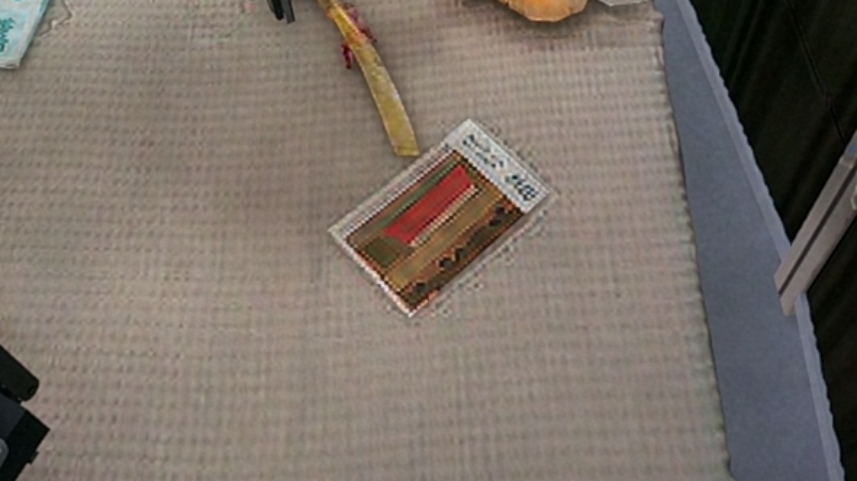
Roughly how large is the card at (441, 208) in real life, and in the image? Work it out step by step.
Real size ≈ 13.8 cm
Edge pixels: (367, 275), (505, 152)
Size in the image = √((505 − 367)² + (275 − 152)²) = 185 px
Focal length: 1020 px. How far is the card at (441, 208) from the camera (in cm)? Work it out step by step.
Depth = focal length × real size / size in the image = 1020 × 13.8 / 185 = 76.1 cm
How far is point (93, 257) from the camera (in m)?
0.736
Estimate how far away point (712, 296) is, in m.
1.390
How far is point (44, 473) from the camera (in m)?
0.651
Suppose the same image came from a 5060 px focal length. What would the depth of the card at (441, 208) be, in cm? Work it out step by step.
Depth = focal length × real size / size in the image = 5060 × 13.8 / 185 = 377.4 cm
